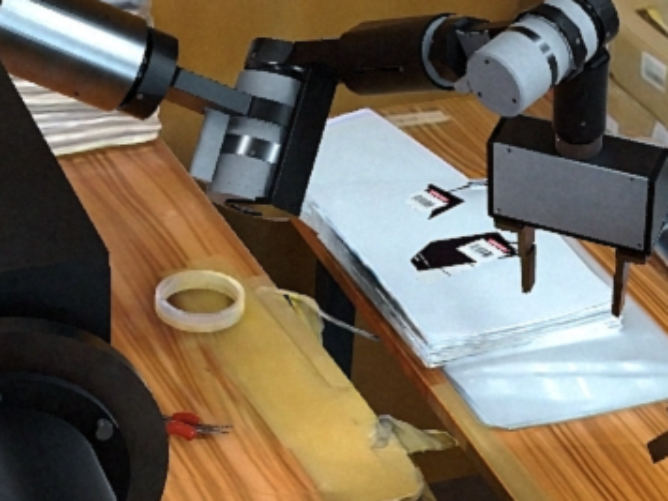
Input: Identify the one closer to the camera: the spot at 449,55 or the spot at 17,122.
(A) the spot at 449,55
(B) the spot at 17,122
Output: (B) the spot at 17,122
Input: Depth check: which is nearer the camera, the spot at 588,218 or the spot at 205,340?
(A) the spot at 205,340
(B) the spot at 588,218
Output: (B) the spot at 588,218
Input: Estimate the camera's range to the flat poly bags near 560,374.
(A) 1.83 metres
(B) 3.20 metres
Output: (A) 1.83 metres
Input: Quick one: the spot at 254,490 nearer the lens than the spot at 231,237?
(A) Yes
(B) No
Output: (A) Yes
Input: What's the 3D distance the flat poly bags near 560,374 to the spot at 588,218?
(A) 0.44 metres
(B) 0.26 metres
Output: (B) 0.26 metres
